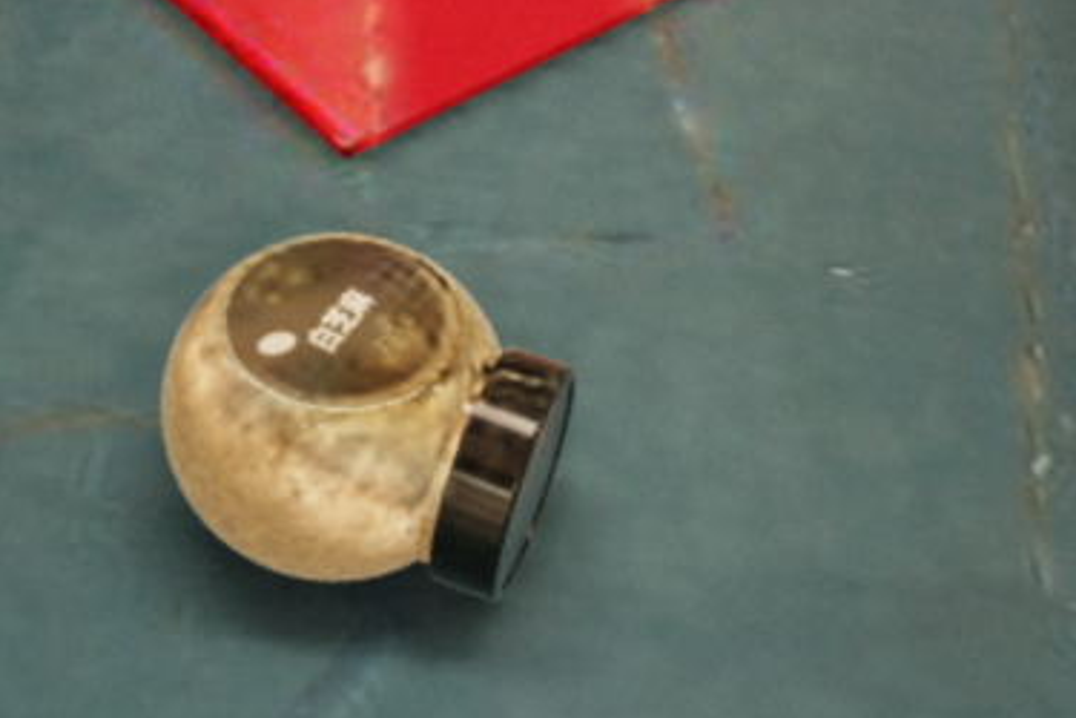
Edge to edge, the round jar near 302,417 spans seventy-eight millimetres.
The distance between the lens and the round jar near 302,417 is four hundred fourteen millimetres.
